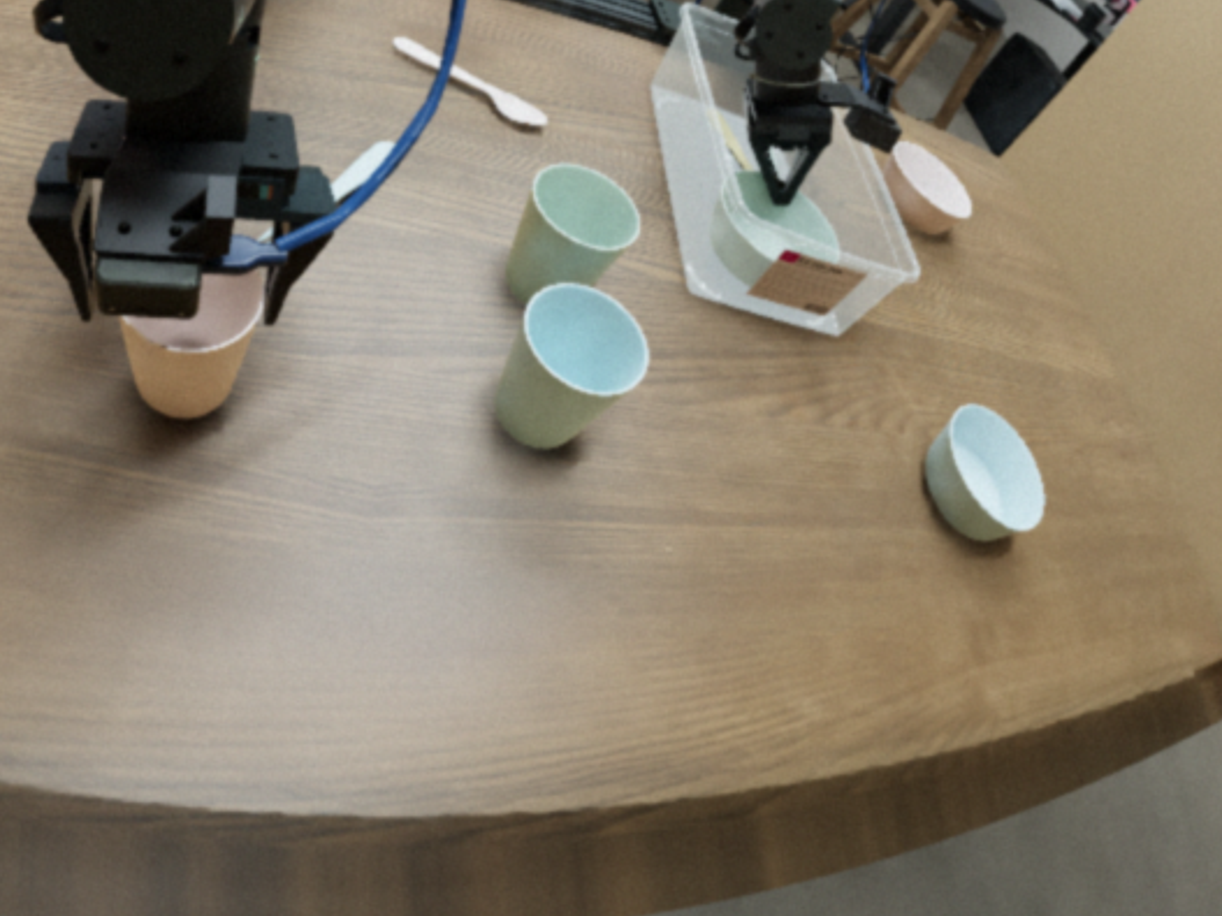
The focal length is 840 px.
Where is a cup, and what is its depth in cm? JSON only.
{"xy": [564, 386], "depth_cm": 44.2}
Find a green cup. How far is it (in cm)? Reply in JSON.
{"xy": [557, 233], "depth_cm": 51.1}
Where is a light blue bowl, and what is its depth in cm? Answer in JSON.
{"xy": [1000, 481], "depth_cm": 65.0}
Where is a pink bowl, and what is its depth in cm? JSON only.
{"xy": [912, 175], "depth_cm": 92.3}
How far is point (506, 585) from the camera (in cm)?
45.1
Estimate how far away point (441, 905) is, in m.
0.335
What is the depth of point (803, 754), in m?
0.448
